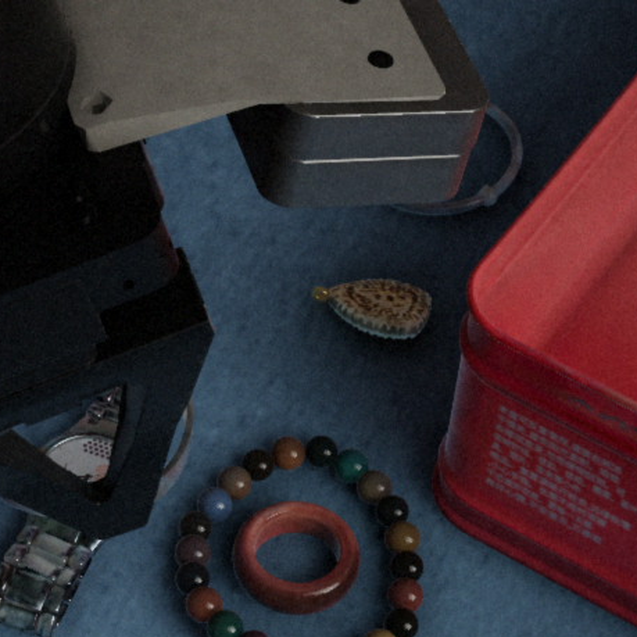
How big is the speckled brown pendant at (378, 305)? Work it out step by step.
Actual size: about 3.0 cm
Edges: (314, 287), (427, 319)
Size in the image = sqrt((427 - 314)^2 + (319 - 287)^2) = 117 px
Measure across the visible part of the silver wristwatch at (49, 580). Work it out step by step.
Actual size: about 1.9 cm
Edges: (4, 556), (74, 594)
Size in the image = sqrt((74 - 4)^2 + (594 - 556)^2) = 80 px
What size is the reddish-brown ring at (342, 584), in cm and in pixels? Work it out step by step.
Actual size: about 2.9 cm
Edges: (231, 558), (359, 558)
Size in the image = 359 - 231 = 128 px
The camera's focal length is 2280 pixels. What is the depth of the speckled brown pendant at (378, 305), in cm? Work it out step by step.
Depth = focal length * actual size / size in the image = 2280 * 3.0 / 117 = 58.5 cm
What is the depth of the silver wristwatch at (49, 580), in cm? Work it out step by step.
Depth = focal length * actual size / size in the image = 2280 * 1.9 / 80 = 54.1 cm
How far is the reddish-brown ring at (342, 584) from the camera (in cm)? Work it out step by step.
Depth = focal length * actual size / size in the image = 2280 * 2.9 / 128 = 51.7 cm
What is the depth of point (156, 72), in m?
0.414
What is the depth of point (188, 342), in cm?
41.7
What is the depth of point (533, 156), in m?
0.624
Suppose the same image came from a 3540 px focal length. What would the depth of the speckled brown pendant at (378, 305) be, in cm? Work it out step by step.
Depth = focal length * actual size / size in the image = 3540 * 3.0 / 117 = 90.8 cm
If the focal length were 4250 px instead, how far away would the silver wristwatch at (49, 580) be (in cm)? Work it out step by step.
Depth = focal length * actual size / size in the image = 4250 * 1.9 / 80 = 100.9 cm
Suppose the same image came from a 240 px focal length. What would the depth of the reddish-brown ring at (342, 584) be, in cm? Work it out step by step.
Depth = focal length * actual size / size in the image = 240 * 2.9 / 128 = 5.4 cm
